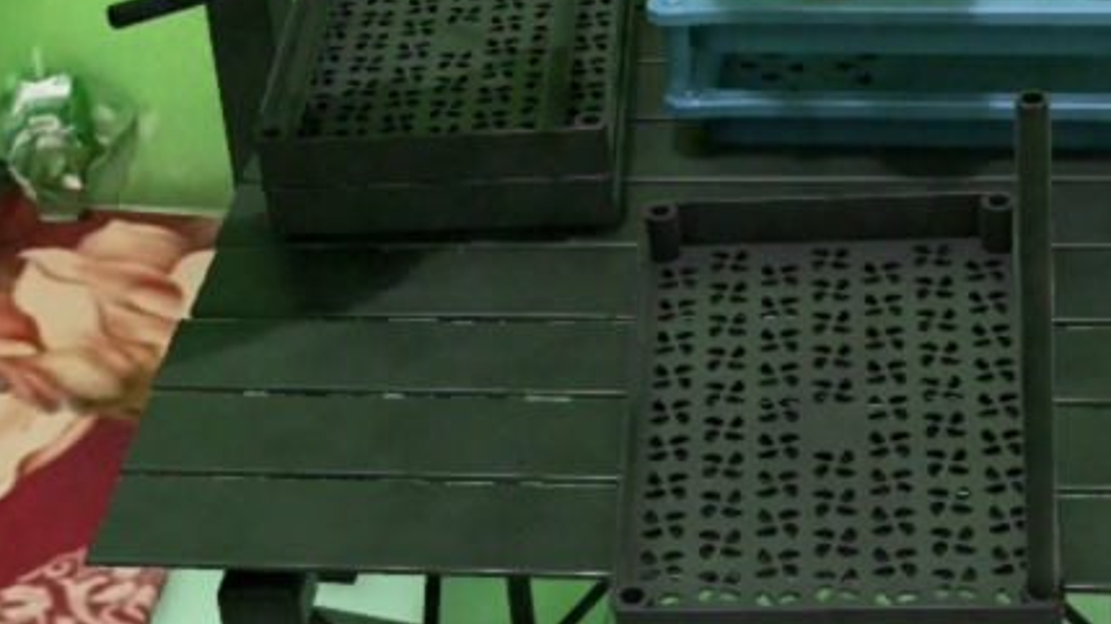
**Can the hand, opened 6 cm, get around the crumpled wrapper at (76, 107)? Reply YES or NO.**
NO

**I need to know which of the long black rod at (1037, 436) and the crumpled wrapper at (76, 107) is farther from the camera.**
the crumpled wrapper

